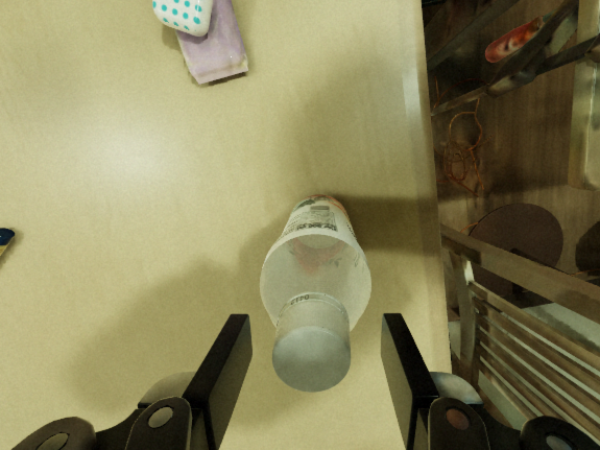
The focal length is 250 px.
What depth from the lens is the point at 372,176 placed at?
0.27 meters

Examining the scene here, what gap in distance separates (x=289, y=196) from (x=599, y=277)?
160.7cm

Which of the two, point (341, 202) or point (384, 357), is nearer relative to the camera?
point (384, 357)

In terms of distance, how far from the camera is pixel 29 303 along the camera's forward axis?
1.183 ft

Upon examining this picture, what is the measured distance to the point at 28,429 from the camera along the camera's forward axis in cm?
42.4

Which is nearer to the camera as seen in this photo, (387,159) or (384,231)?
(387,159)

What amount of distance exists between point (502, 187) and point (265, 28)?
1145mm

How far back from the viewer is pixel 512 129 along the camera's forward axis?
90.8 cm

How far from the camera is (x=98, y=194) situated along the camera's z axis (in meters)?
0.31

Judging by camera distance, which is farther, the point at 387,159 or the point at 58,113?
the point at 58,113

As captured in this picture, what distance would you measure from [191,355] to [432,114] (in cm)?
57.3

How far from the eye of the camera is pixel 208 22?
0.23m

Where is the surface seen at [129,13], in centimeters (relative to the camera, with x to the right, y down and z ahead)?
(-15.8, -20.2, 25.8)

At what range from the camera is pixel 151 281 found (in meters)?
0.34

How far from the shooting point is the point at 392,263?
298mm

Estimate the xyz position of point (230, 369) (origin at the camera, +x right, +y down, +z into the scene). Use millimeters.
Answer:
(-21, 46, 83)

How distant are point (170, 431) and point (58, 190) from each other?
361mm
